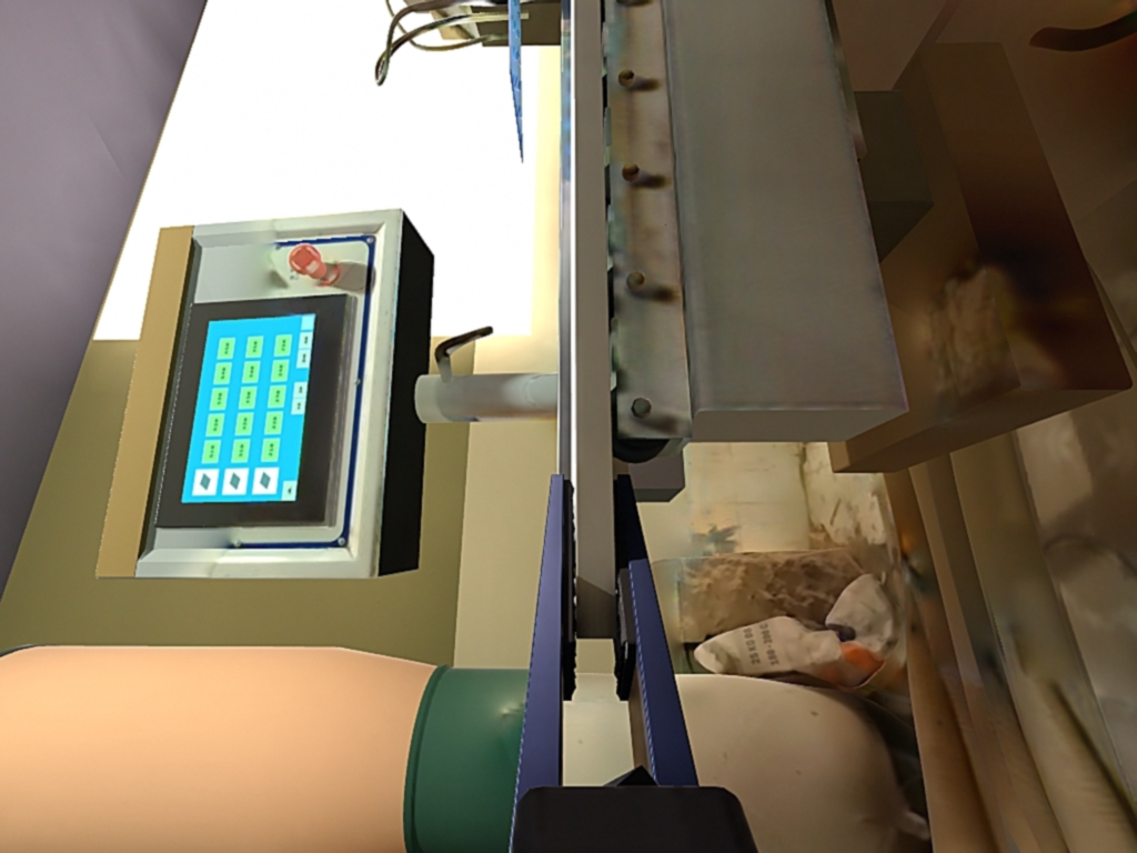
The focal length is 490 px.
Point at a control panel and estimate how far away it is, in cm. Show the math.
Location: (364, 273)
Opposite edges: (243, 221), (256, 578)
Size in the image = √((256 − 243)² + (578 − 221)²) = 357 px
Physical size ≈ 44.2 cm
Depth = focal length × physical size ÷ size in the image = 490 × 44.2 ÷ 357 = 60.7 cm
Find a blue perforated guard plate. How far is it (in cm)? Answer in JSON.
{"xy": [516, 82], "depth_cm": 38.7}
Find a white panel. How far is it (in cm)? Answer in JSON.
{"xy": [592, 317], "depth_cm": 13.3}
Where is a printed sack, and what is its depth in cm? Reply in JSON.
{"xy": [873, 634], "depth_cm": 135.3}
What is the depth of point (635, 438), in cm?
16.8
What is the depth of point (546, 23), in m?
0.729
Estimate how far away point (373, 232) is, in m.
0.604
